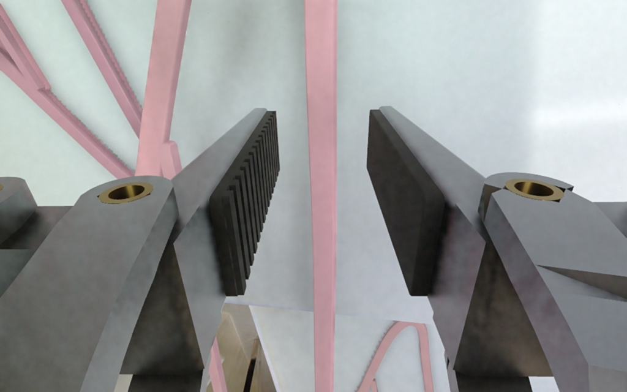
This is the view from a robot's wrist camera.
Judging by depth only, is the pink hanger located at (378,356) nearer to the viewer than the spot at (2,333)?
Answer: no
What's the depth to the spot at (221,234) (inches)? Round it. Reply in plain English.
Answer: The distance from the camera to the spot at (221,234) is 2 in.
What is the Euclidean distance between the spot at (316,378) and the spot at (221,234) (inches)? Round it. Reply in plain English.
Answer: The spot at (316,378) and the spot at (221,234) are 6 in apart.
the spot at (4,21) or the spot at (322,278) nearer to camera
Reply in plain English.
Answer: Between the spot at (4,21) and the spot at (322,278), the one that comes first in depth is the spot at (322,278).
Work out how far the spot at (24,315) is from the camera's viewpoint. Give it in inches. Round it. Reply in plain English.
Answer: The spot at (24,315) lies at roughly 1 in from the camera.
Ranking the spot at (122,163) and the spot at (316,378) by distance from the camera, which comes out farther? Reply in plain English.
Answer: Of the spot at (122,163) and the spot at (316,378), the camera is farther from the spot at (122,163).
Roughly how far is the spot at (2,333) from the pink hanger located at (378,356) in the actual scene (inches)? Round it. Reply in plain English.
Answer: The distance of the spot at (2,333) from the pink hanger located at (378,356) is about 16 in.
